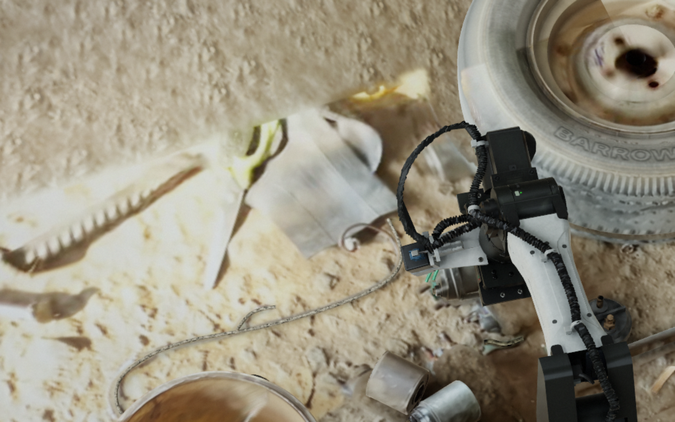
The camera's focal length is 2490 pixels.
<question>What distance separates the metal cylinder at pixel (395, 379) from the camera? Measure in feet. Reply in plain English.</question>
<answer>The depth is 9ft.</answer>
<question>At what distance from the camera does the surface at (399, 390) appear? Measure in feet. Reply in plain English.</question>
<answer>I'd estimate 9ft.</answer>
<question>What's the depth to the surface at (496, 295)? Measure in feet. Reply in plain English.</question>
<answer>I'd say 9ft.</answer>
